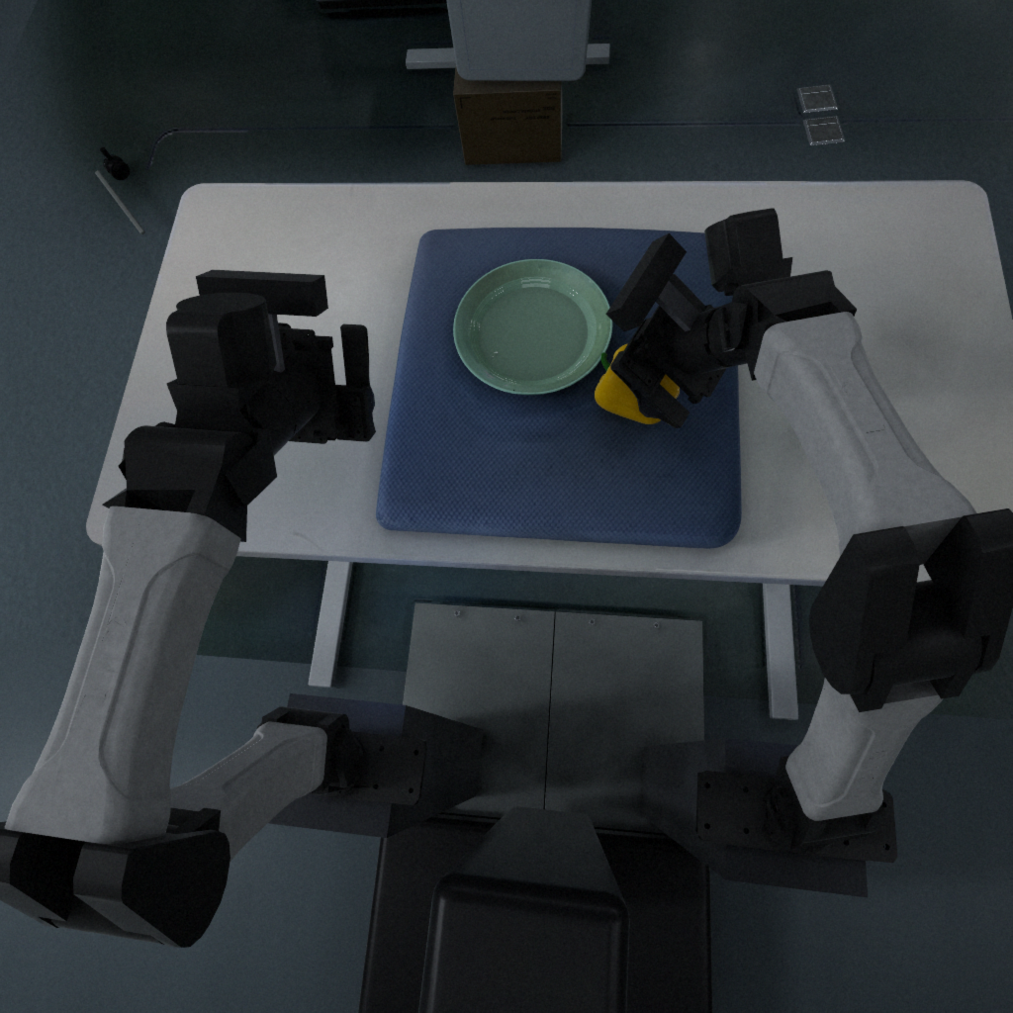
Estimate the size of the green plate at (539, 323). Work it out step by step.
True size ≈ 20.1 cm
Opposite edges: (453, 326), (612, 326)
Apparent size = 612 − 453 = 159 px
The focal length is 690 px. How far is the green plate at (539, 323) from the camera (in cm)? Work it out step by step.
Depth = focal length × true size / apparent size = 690 × 20.1 / 159 = 87.2 cm
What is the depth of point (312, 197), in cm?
106.5
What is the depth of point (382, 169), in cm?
223.5
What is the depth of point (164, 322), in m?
1.006
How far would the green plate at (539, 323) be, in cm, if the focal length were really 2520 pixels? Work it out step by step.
Depth = focal length × true size / apparent size = 2520 × 20.1 / 159 = 318.6 cm
